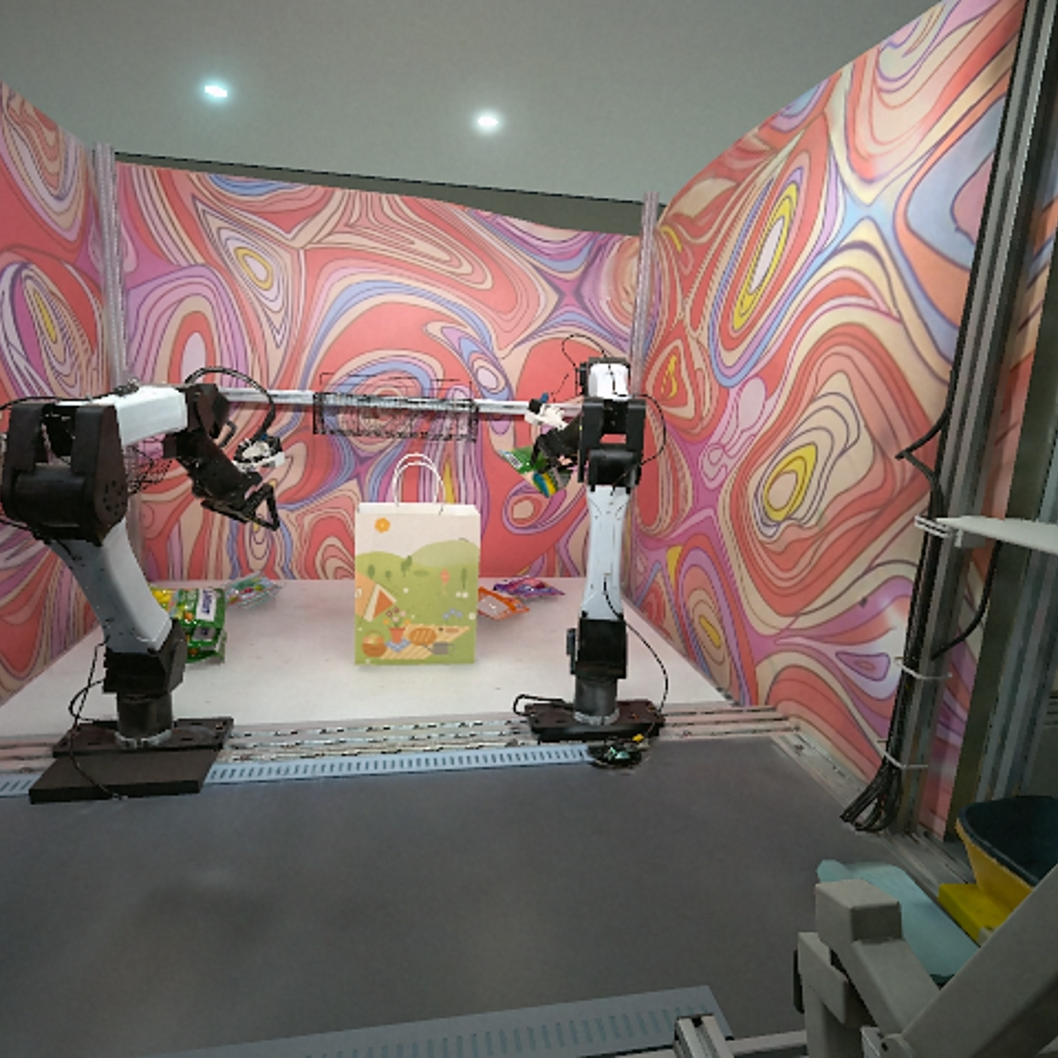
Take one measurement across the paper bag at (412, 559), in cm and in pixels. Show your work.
Real span ≈ 20.6 cm
Edge pixels: (354, 559), (477, 559)
Span in pixels = 477 - 354 = 123 px
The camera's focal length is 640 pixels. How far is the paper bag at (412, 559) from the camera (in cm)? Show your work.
Depth = focal length · real span / span in pixels = 640 · 20.6 / 123 = 107.2 cm
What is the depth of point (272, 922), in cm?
58.3
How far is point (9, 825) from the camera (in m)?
0.692
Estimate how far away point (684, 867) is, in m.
0.674
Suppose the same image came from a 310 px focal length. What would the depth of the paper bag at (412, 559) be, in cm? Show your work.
Depth = focal length · real span / span in pixels = 310 · 20.6 / 123 = 51.9 cm
